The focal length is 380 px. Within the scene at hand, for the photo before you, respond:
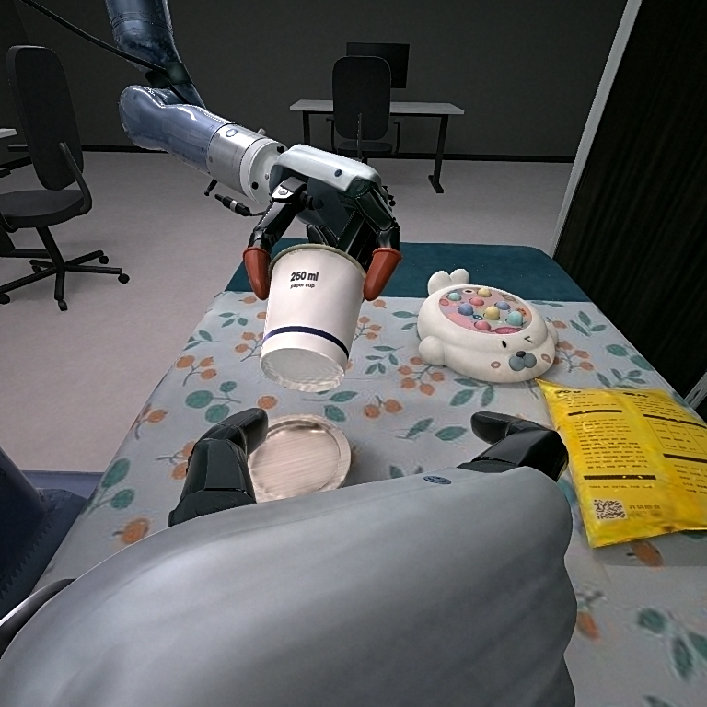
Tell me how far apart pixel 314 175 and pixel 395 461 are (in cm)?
30.2

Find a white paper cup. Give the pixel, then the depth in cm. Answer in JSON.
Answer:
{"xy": [303, 305], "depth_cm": 22.9}

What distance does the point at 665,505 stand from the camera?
353 millimetres

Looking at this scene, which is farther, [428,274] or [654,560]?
[428,274]

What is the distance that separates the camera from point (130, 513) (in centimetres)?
37.5

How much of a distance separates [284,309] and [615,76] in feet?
3.088

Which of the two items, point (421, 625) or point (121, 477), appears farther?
point (121, 477)

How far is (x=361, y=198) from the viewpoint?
0.276 metres

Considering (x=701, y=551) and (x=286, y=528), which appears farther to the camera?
(x=701, y=551)

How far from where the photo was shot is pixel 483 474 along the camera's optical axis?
0.284 feet

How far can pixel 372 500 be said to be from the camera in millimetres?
70

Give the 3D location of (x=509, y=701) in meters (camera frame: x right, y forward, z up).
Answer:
(0.026, 0.064, -0.059)

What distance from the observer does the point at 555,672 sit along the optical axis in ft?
0.258

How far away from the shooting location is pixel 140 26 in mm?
373

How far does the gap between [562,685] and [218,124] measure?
429 mm

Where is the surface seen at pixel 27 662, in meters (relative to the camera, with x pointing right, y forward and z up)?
(-0.040, 0.047, -0.038)

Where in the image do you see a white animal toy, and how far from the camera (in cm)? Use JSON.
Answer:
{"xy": [457, 312], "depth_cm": 59.3}

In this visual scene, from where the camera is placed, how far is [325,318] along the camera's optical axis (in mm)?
229

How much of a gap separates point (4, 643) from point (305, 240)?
943 millimetres
